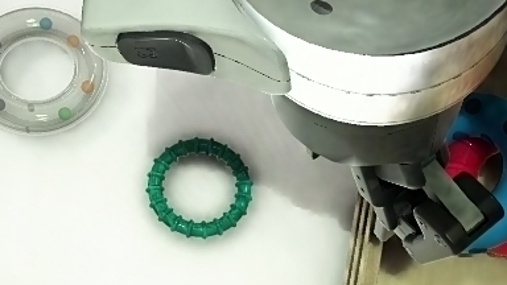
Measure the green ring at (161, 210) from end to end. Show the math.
True size ≈ 6.1 cm
Edges: (161, 154), (237, 221)
Size in pixels = √((237 − 161)² + (221 − 154)²) = 101 px
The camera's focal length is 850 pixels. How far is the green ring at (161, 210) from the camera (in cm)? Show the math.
Distance from the camera = focal length × true size ÷ size in pixels = 850 × 6.1 ÷ 101 = 51.3 cm
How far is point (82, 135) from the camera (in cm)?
51.4
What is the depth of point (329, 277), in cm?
51.1
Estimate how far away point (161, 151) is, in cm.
51.9
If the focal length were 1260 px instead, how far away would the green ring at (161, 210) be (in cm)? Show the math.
Distance from the camera = focal length × true size ÷ size in pixels = 1260 × 6.1 ÷ 101 = 76.1 cm
